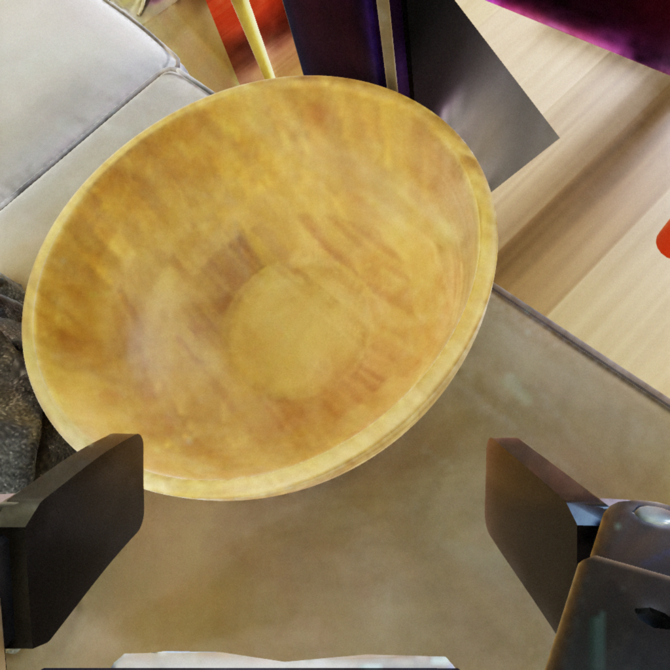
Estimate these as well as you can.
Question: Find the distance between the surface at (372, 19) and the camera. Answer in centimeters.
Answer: 26.7 cm.

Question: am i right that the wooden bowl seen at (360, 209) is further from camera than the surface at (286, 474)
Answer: Yep.

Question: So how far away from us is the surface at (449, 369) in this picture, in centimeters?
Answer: 20.0 cm.

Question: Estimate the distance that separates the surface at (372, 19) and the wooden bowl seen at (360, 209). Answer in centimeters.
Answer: 12.5 cm.

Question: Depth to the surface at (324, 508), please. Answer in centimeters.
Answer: 31.5 cm.

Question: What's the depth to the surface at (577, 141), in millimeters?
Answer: 968 mm.

